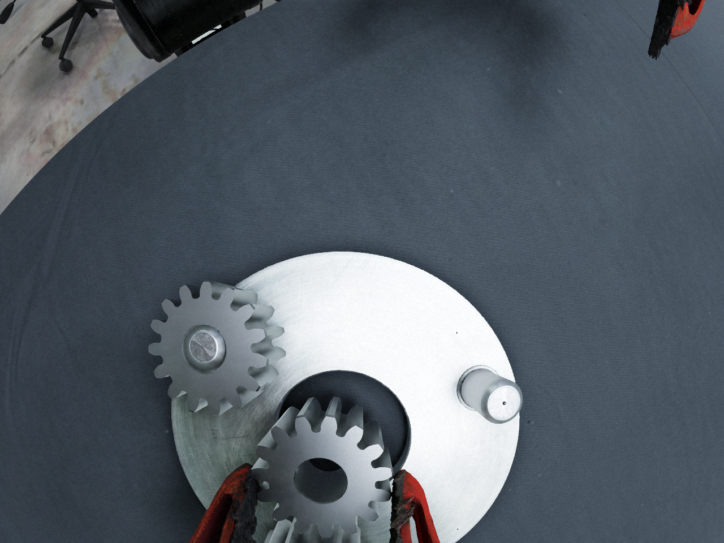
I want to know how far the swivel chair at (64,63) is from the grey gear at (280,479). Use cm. Straight line: 199.1 cm.
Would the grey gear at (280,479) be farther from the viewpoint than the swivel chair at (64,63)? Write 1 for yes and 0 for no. 0
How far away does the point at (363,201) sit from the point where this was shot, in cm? 14.2 cm from the camera.
